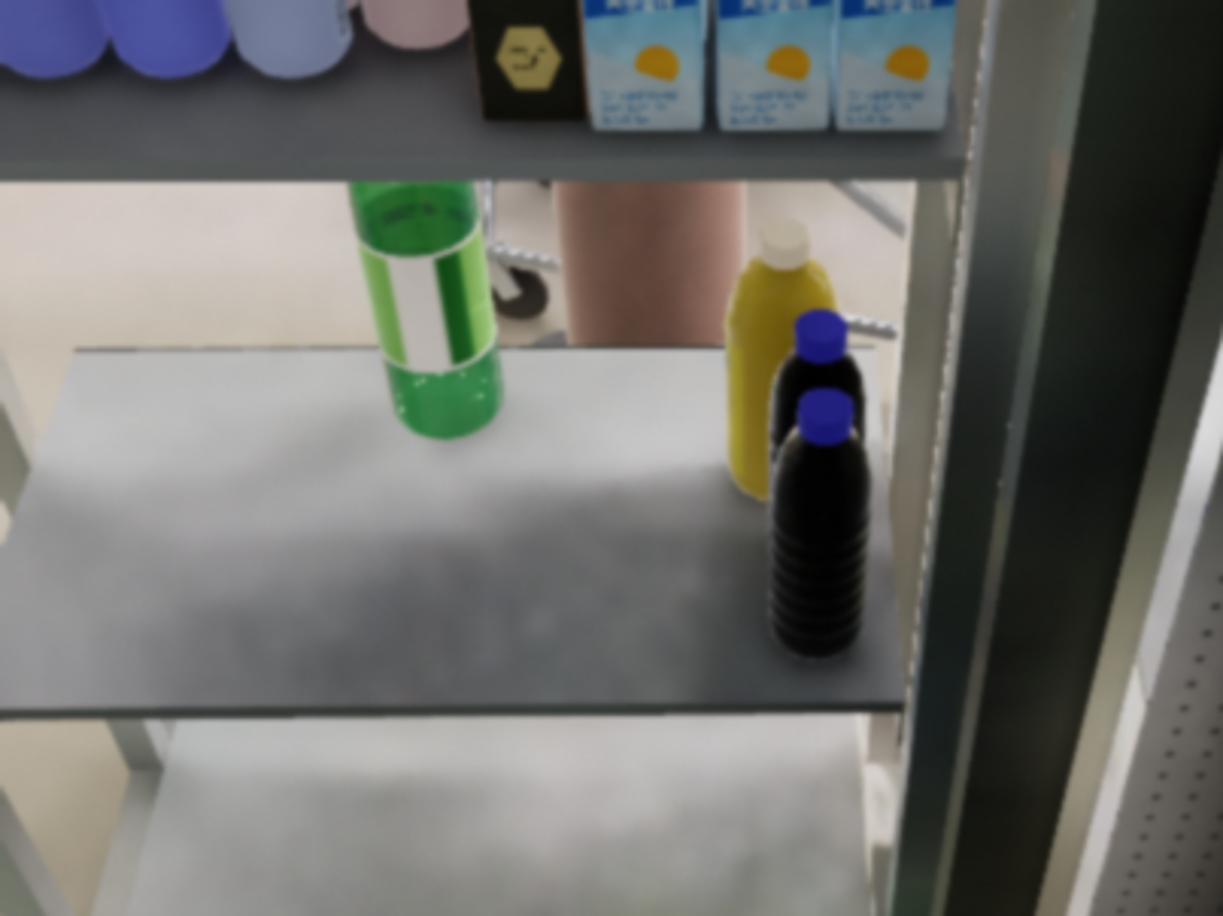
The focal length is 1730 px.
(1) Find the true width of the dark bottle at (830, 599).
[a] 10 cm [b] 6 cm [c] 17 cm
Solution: [b] 6 cm
